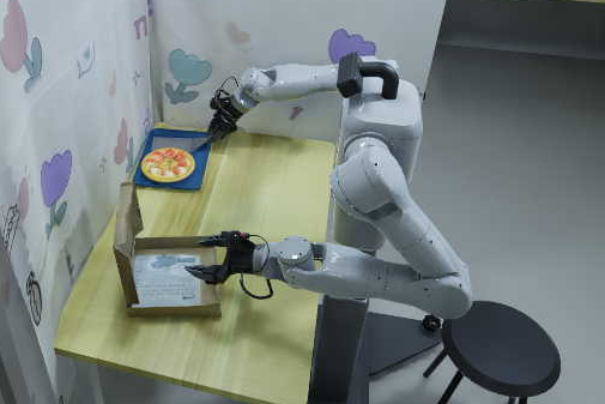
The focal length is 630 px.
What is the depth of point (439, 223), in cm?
284.5
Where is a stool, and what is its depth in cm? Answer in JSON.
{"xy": [500, 335], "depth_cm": 181.5}
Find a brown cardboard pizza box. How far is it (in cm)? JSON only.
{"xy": [126, 218], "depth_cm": 145.4}
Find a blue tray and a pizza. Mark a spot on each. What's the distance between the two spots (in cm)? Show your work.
Blue tray: at (201, 155), depth: about 204.9 cm
Pizza: at (162, 166), depth: about 197.6 cm
Gap in the image plane: about 12.8 cm
Depth gap = 204.9 - 197.6 = 7.3 cm
Distance = sqrt(gap in the image plane^2 + depth gap^2) = sqrt(12.8^2 + 7.3^2) = 14.7 cm
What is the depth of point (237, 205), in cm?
185.8
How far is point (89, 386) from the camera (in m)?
1.60
